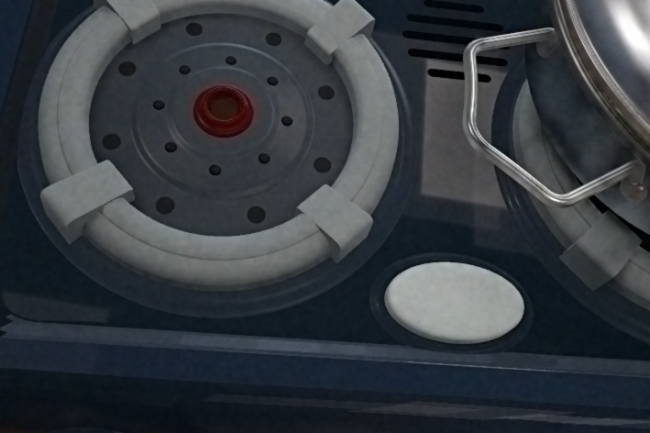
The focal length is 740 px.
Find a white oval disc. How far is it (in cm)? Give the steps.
Position in the image: (471, 315)
Endpoints: (385, 303), (523, 303)
Size in the image = 523 - 385 = 138 px
True size ~ 2.9 cm
Distance from the camera = focal length * true size / size in the image = 740 * 2.9 / 138 = 15.6 cm
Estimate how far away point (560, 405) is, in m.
0.146
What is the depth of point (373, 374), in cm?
14.4
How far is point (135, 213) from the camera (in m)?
0.148
